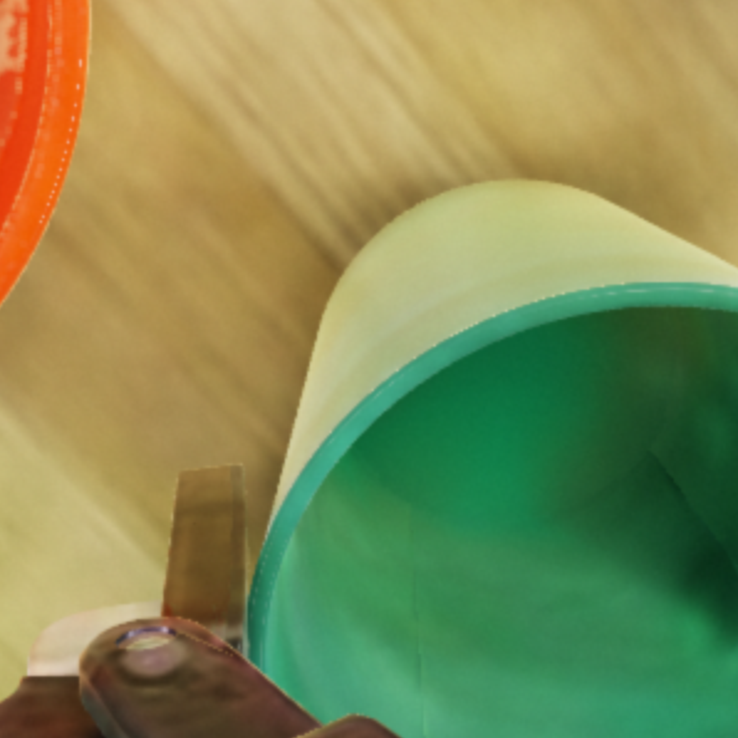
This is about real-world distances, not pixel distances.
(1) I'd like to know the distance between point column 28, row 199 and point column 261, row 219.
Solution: 6.1 cm
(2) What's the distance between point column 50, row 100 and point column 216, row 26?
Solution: 5.6 cm
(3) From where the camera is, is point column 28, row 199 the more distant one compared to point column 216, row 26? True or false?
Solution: False
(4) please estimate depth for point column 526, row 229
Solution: 16.5 cm
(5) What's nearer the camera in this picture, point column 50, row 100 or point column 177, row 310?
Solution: Point column 50, row 100
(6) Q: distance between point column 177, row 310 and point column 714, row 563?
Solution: 8.4 cm
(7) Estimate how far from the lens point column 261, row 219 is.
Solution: 21.1 cm
